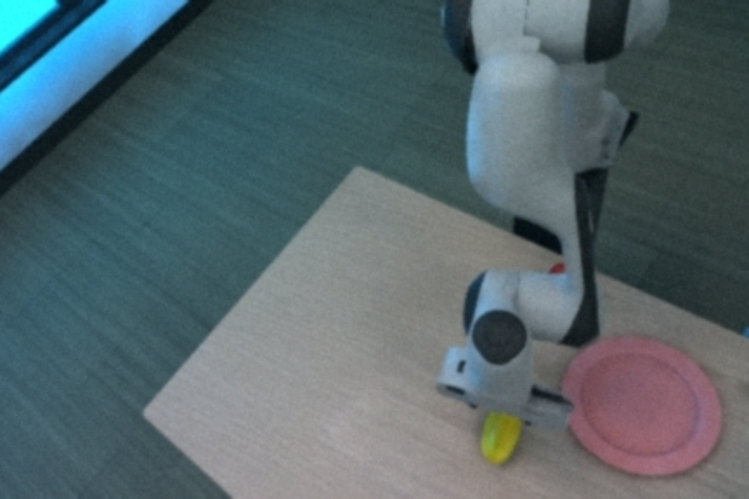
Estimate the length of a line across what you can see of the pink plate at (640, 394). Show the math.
Physical span ≈ 24.3 cm
Opposite edges: (641, 338), (641, 474)
Span in pixels = 474 − 338 = 136 px
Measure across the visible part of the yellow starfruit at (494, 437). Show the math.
Physical span ≈ 5.8 cm
Opposite edges: (482, 435), (516, 442)
Span in pixels = √((516 − 482)² + (442 − 435)²) = 35 px
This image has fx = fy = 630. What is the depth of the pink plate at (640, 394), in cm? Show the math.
Distance = focal length × physical span / span in pixels = 630 × 24.3 / 136 = 112.6 cm
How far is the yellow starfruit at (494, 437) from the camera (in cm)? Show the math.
Distance = focal length × physical span / span in pixels = 630 × 5.8 / 35 = 104.4 cm
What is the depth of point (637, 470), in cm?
103.7
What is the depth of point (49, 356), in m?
2.37
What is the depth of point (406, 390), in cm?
122.9
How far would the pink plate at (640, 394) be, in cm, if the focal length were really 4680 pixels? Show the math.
Distance = focal length × physical span / span in pixels = 4680 × 24.3 / 136 = 836.2 cm
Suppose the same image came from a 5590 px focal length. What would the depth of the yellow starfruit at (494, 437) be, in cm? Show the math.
Distance = focal length × physical span / span in pixels = 5590 × 5.8 / 35 = 926.3 cm
